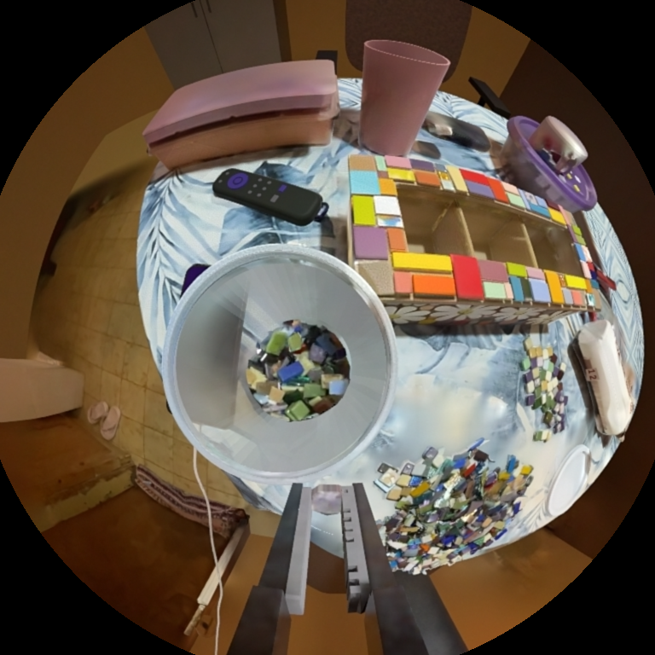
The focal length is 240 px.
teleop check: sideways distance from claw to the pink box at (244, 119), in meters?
left 0.099 meters

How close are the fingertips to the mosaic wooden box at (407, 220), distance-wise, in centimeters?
24.6 centimeters

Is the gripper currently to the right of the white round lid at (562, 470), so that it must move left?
no

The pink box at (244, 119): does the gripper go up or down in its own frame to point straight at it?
up

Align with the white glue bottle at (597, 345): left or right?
right

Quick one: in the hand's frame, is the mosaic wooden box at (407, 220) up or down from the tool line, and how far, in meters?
up 0.171 meters

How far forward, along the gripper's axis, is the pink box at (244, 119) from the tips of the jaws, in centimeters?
13.1 centimeters

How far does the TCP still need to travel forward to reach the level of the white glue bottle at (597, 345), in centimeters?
9.7 centimeters

